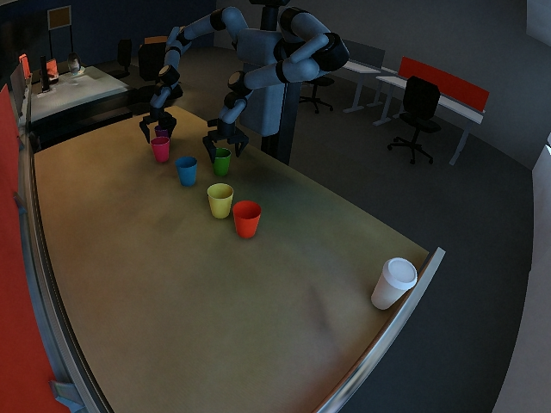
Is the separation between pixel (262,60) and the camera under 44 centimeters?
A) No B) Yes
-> A)
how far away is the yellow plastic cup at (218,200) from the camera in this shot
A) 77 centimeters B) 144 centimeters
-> A)
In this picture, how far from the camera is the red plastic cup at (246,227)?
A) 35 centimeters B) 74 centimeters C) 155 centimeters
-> B)
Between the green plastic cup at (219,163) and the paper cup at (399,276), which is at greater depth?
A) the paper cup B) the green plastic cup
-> B)
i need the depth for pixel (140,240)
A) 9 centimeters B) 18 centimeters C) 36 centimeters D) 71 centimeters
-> D)
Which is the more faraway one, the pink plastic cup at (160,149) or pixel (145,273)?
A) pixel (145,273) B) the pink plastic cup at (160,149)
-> B)
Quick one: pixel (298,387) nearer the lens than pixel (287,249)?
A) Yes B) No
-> A)
